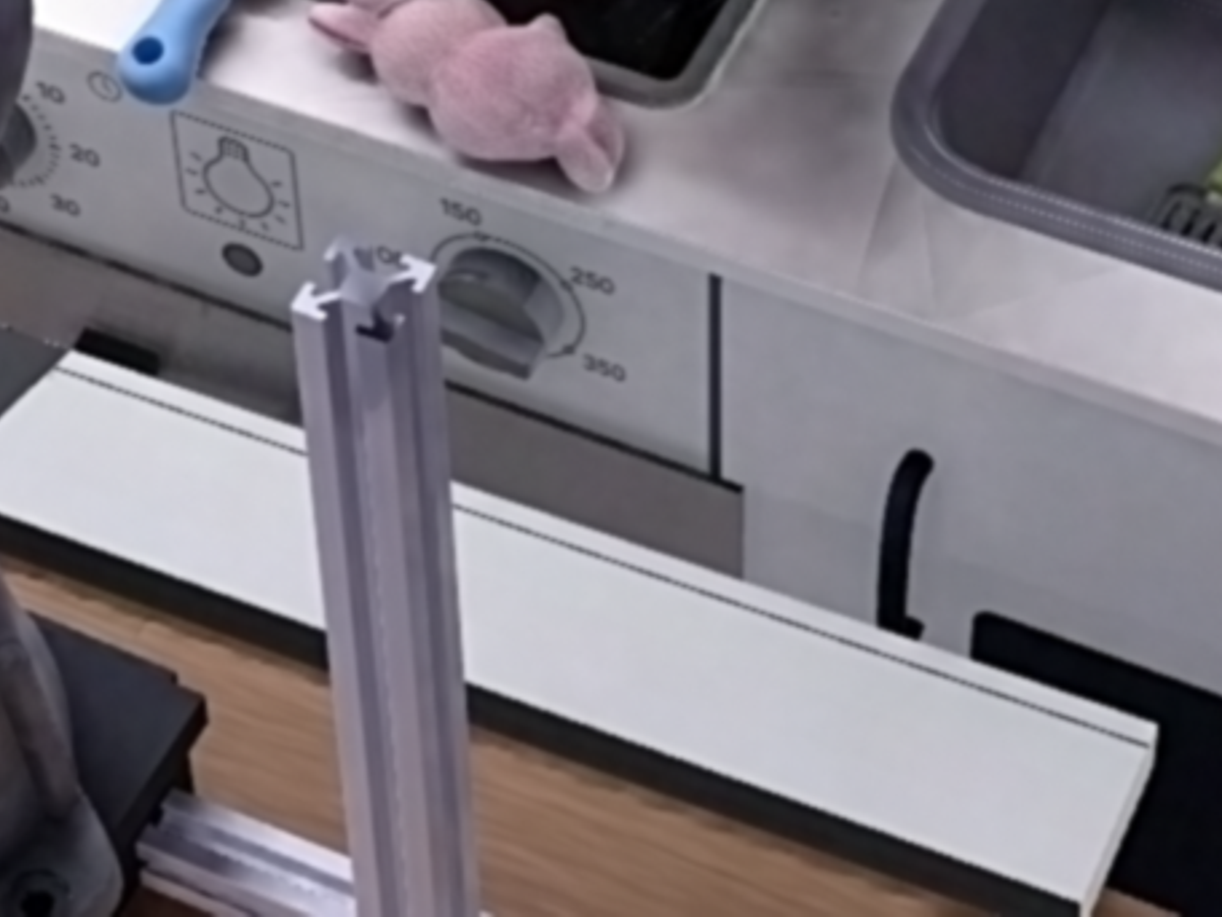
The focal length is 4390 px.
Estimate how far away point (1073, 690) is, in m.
1.299
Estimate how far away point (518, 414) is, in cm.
133.3
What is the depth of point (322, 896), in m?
1.124
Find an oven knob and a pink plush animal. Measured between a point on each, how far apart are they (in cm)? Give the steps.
Oven knob: at (494, 301), depth ≈ 128.0 cm
Pink plush animal: at (443, 63), depth ≈ 124.7 cm
Difference across the image ≈ 7.1 cm
Depth difference = 128.0 − 124.7 = 3.3 cm
Total distance = √(difference across the image² + depth difference²) = √(7.1² + 3.3²) = 7.8 cm
